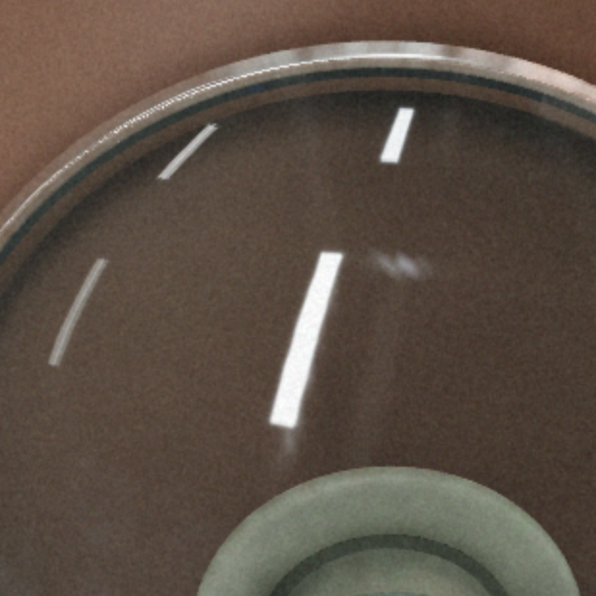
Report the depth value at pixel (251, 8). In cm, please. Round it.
16 cm.
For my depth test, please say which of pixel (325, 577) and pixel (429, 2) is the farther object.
Pixel (429, 2).
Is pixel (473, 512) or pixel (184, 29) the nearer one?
Pixel (473, 512).
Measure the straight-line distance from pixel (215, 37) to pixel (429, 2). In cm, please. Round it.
5 cm.
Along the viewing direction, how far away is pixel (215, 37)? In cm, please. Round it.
16 cm.
